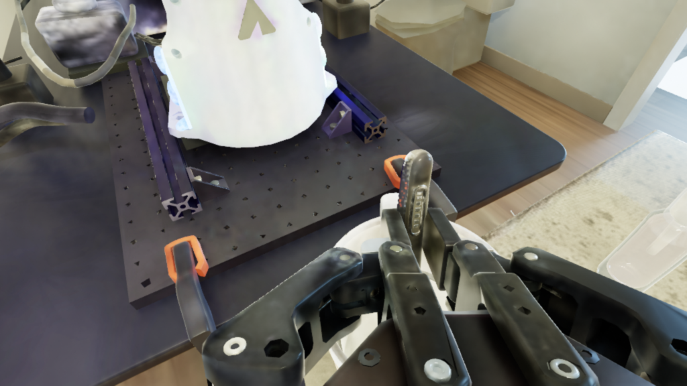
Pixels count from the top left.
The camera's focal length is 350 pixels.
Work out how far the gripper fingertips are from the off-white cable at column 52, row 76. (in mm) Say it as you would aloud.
four hundred millimetres
